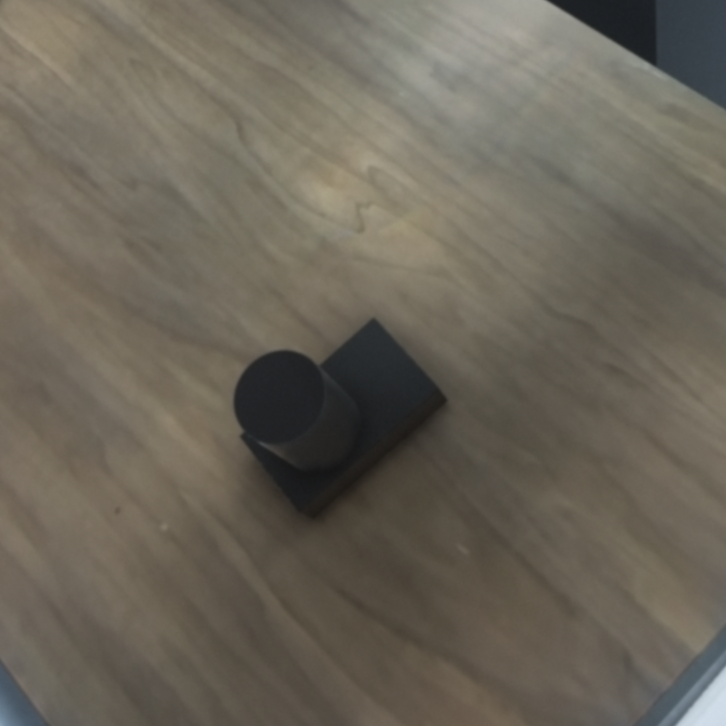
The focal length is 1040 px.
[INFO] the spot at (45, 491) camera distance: 28.5 inches
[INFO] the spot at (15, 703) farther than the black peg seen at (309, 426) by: 7.5 inches
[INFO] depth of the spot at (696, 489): 24.0 inches
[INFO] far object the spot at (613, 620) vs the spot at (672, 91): the spot at (672, 91)
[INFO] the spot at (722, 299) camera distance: 25.2 inches
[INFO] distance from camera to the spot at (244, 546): 26.5 inches
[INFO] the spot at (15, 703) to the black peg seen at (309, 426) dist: 14.5 inches
